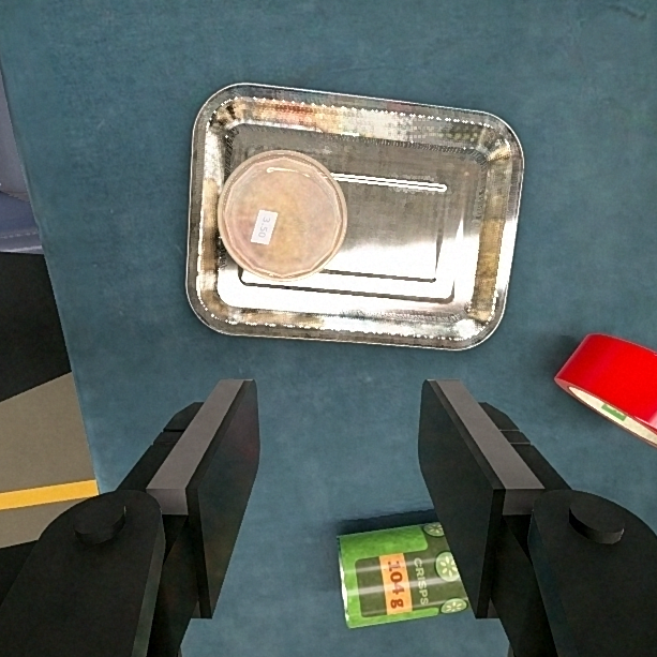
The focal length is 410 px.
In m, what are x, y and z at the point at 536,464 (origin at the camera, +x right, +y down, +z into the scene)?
(0.032, 0.021, 0.063)

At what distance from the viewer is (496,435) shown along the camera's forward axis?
63mm

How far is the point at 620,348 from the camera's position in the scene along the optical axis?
0.946 ft

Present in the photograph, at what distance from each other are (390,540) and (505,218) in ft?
0.91

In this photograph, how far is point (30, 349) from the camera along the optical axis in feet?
1.39

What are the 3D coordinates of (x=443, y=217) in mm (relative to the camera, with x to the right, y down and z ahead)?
(95, -93, 335)

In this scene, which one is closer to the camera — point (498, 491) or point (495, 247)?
point (498, 491)

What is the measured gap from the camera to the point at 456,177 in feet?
1.08

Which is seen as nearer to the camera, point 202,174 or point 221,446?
point 221,446

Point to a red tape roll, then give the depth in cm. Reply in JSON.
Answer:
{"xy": [644, 406], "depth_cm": 26.9}

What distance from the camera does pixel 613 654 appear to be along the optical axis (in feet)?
0.10

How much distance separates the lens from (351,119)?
1.020 ft

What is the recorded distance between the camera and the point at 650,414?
26.7 cm

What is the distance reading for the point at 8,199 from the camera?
50.6 cm

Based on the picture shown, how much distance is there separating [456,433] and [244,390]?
0.04m

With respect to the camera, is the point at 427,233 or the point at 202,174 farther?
the point at 427,233

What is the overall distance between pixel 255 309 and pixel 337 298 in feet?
0.22

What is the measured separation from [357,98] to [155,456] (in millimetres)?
312
